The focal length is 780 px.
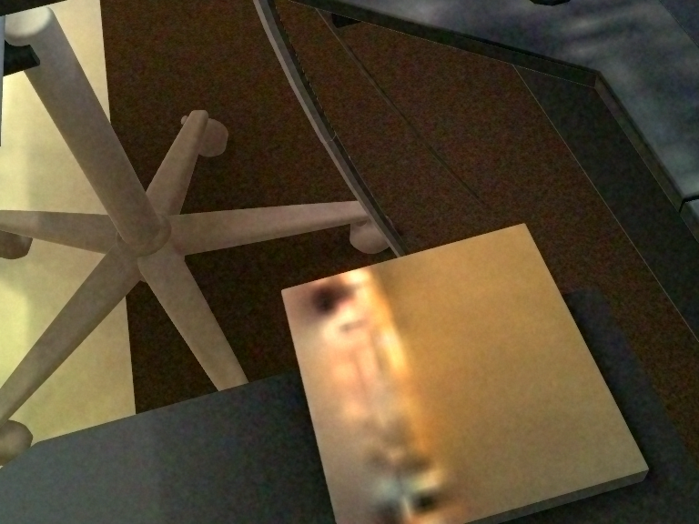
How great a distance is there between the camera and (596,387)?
0.294 meters

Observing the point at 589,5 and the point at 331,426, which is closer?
the point at 589,5

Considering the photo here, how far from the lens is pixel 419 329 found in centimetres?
31.8

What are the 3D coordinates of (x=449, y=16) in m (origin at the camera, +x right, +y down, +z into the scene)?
(0.015, -0.037, 0.117)

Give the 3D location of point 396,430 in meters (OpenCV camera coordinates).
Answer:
(0.018, 0.064, 0.294)

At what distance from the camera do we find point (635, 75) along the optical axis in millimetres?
105

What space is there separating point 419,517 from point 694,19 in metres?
0.205

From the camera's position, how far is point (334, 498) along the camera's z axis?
28.1 cm

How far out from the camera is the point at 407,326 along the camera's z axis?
32.0 centimetres

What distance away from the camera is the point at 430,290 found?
0.329 metres

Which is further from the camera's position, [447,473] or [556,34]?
[447,473]

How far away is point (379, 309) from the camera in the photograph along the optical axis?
1.070 ft

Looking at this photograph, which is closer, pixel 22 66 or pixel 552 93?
pixel 552 93

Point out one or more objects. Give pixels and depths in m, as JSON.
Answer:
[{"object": "flat box", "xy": [436, 395], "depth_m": 0.300}]

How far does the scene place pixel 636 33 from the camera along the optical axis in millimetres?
110

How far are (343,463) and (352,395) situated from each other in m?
0.028

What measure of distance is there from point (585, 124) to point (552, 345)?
0.194 meters
